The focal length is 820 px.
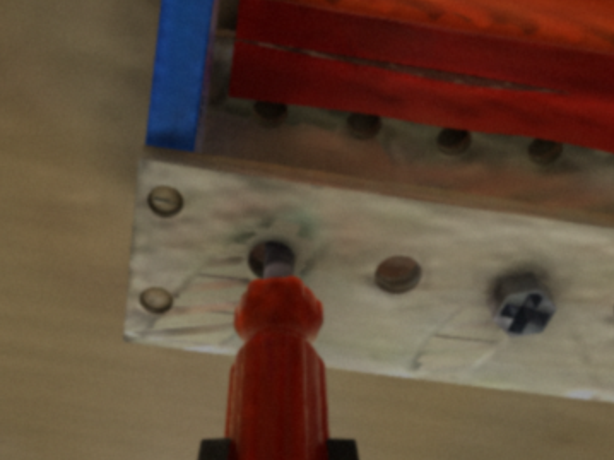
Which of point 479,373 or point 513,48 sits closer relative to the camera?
point 479,373

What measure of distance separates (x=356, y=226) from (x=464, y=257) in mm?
36

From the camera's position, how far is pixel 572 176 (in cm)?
37.2

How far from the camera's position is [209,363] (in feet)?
1.44

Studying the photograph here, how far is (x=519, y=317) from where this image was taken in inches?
10.51

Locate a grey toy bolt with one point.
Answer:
(512, 298)

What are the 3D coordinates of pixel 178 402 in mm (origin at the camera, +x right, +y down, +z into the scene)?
(-72, 97, 454)

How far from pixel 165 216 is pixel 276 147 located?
0.392ft

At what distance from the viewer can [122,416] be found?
0.46m

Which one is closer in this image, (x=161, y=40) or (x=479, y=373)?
(x=161, y=40)

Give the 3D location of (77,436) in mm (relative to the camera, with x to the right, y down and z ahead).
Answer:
(-133, 120, 467)

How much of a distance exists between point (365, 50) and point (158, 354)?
0.20 metres

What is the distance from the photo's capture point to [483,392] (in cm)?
45.6

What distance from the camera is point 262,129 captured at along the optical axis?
13.93 inches

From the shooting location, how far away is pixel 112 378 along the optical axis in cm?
44.3

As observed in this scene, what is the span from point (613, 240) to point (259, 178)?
0.364 ft

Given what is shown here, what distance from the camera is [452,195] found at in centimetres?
25.3

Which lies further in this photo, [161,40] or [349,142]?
[349,142]
